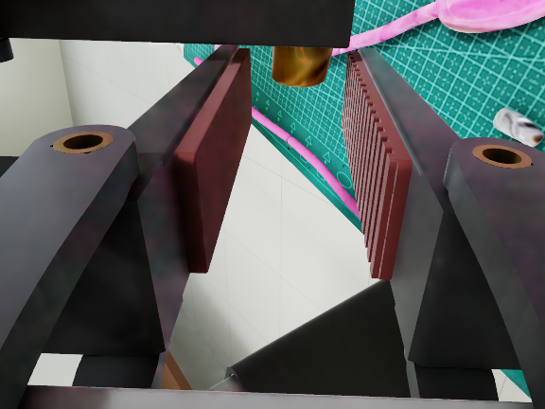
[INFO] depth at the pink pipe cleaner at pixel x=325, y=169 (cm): 31
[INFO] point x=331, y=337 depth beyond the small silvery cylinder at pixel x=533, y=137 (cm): 38
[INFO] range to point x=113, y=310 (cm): 5
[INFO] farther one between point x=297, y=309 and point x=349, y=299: point x=297, y=309
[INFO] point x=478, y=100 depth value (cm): 21
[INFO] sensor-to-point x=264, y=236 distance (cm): 193
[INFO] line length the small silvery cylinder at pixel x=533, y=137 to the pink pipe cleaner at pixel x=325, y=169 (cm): 15
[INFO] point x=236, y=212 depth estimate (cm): 209
